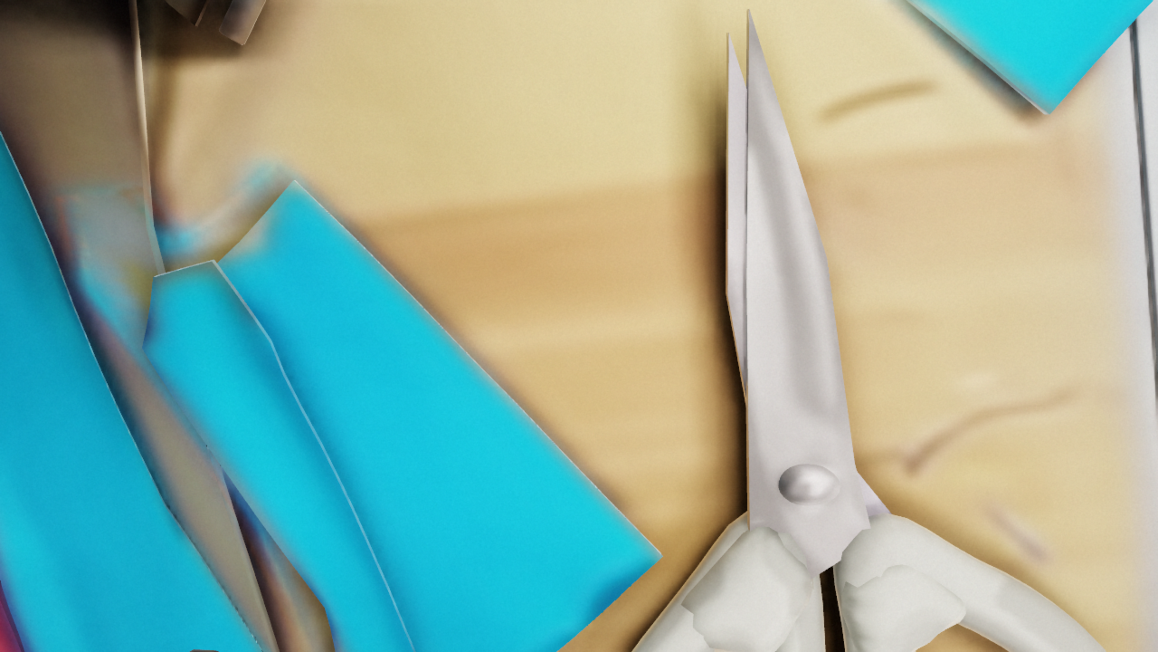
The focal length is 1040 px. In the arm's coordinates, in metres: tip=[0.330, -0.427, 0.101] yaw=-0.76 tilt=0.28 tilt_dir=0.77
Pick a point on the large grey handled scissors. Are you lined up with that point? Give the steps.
Large grey handled scissors: at (808, 485)
Where the gripper would land: (576, 491)
Offset right in the image ≈ 0.037 m
Offset up in the image ≈ 0.003 m
Image right, in the arm's axes = (cos(yaw), sin(yaw)) = (cos(-0.76), sin(-0.76)) = (0.725, -0.689)
Image up, in the arm's axes = (-sin(yaw), cos(yaw)) = (0.689, 0.725)
Move = offset right × image right + offset up × image up = 0.037 × (0.725, -0.689) + 0.003 × (0.689, 0.725) = (0.029, -0.023) m
Target = tip + move = (0.330, -0.427) + (0.029, -0.023) = (0.359, -0.450) m
Distance to move = √(0.029² + (-0.023)²) = 0.037 m
Lined up (within 0.02 m)? 0.037 ≥ 0.02, so no
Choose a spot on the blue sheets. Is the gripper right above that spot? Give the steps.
Blue sheets: at (254, 417)
Where the gripper would land: (576, 491)
Offset right in the image ≈ -0.050 m
Offset up in the image ≈ 0.015 m
Image right, in the arm's axes = (cos(yaw), sin(yaw)) = (cos(-0.76), sin(-0.76)) = (0.725, -0.689)
Image up, in the arm's axes = (-sin(yaw), cos(yaw)) = (0.689, 0.725)
Move = offset right × image right + offset up × image up = -0.050 × (0.725, -0.689) + 0.015 × (0.689, 0.725) = (-0.026, 0.045) m
Target = tip + move = (0.330, -0.427) + (-0.026, 0.045) = (0.304, -0.382) m
Distance to move = √((-0.026)² + 0.045²) = 0.052 m
Lined up (within 0.02 m)? 0.052 ≥ 0.02, so no
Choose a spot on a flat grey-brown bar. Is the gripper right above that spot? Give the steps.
Flat grey-brown bar: at (250, 12)
Where the gripper would land: (576, 491)
Offset right in the image ≈ -0.052 m
Offset up in the image ≈ 0.076 m
Image right, in the arm's axes = (cos(yaw), sin(yaw)) = (cos(-0.76), sin(-0.76)) = (0.725, -0.689)
Image up, in the arm's axes = (-sin(yaw), cos(yaw)) = (0.689, 0.725)
Move = offset right × image right + offset up × image up = -0.052 × (0.725, -0.689) + 0.076 × (0.689, 0.725) = (0.015, 0.091) m
Target = tip + move = (0.330, -0.427) + (0.015, 0.091) = (0.345, -0.336) m
Distance to move = √(0.015² + 0.091²) = 0.092 m
Lined up (within 0.02 m)? 0.092 ≥ 0.02, so no
